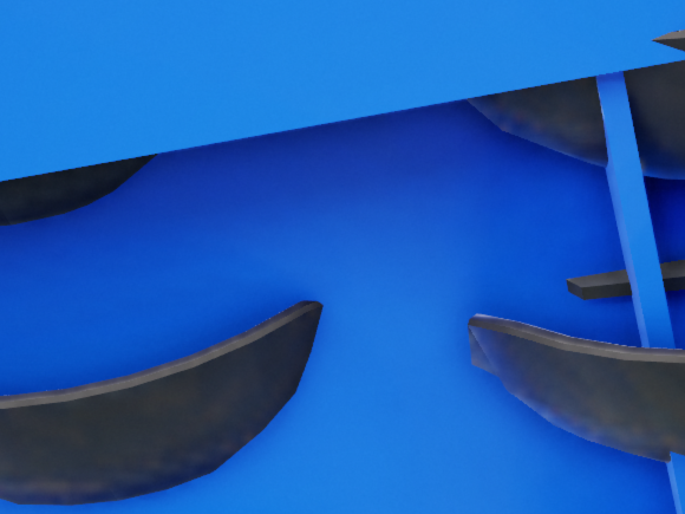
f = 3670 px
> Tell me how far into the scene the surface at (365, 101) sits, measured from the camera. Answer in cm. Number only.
33
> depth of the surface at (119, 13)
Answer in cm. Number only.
32
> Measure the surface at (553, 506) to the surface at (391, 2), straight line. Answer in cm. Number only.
8
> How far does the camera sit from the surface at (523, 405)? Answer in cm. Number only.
37
